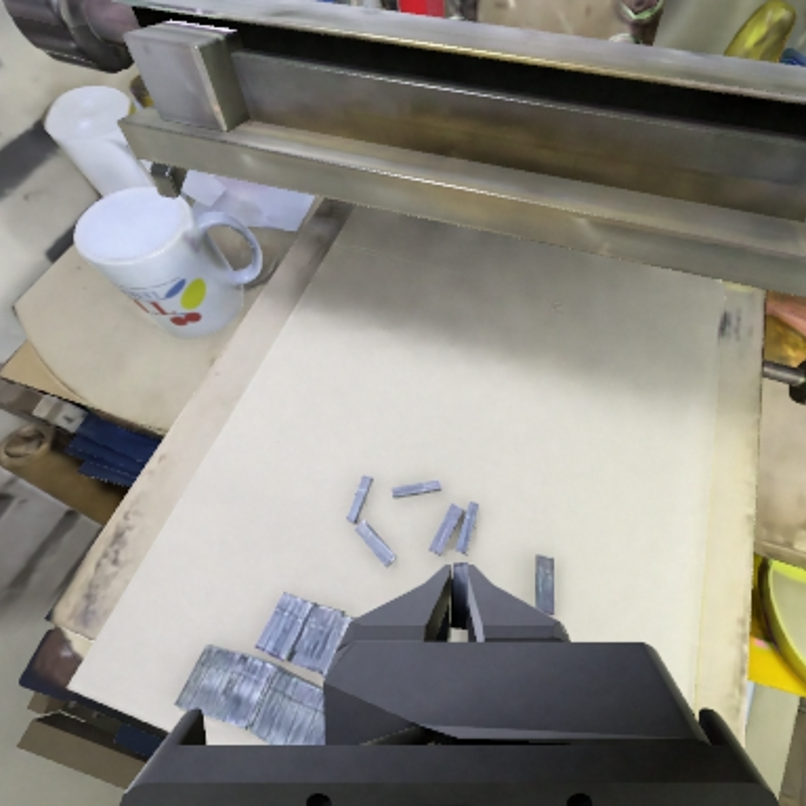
left or right of the jaws: the white mug at pixel 156,271
Answer in JSON.
Answer: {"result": "left"}
Going 0.3 m along the direction the fingers point: short of the white mug at pixel 156,271 still? Answer in JSON.
Answer: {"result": false}
